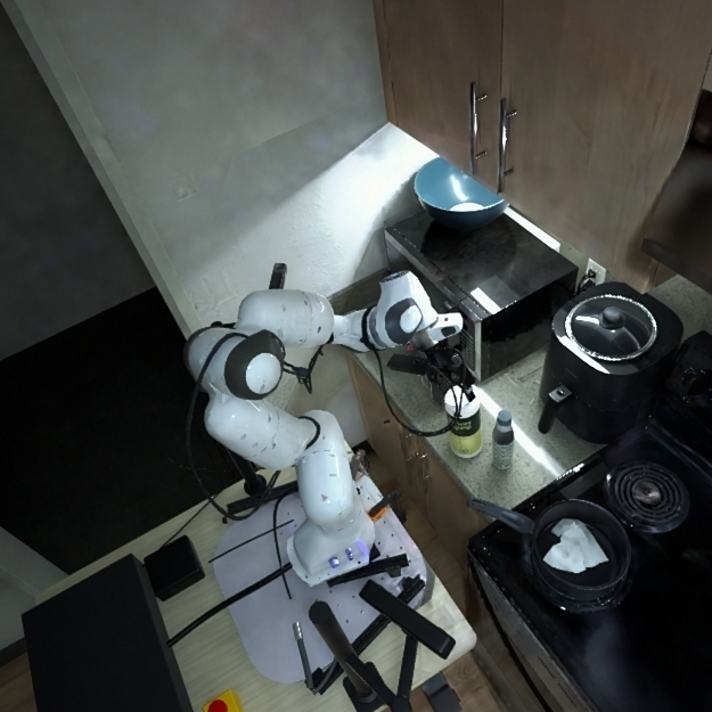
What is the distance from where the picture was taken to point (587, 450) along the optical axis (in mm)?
1555

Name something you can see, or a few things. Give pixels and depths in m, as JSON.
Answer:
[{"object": "white cloth", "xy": [569, 551], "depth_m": 1.319}, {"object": "air fryer basket drawer", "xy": [587, 424], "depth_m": 1.505}, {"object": "dark grey pot", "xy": [604, 573], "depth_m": 1.290}, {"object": "black air fryer", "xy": [581, 376], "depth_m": 1.422}]

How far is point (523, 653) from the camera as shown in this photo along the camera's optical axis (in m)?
1.442

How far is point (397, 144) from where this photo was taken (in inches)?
66.55

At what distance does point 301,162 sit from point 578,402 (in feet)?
3.045

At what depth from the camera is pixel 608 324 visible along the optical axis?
1.386 m

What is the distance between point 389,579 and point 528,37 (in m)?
1.180

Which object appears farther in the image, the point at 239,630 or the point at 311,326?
the point at 239,630

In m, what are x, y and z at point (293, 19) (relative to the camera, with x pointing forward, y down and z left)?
(1.338, -0.743, 0.139)

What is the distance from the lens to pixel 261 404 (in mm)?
1084

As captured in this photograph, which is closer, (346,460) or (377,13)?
(346,460)

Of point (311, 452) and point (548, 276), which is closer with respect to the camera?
point (311, 452)

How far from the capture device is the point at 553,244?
1691 mm

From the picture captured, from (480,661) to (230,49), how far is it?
6.501ft

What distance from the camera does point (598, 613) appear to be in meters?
1.258

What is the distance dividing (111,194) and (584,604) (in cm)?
138.0

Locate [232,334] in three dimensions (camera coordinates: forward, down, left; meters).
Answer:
(0.997, -0.036, 0.203)

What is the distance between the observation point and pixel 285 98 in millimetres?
1443
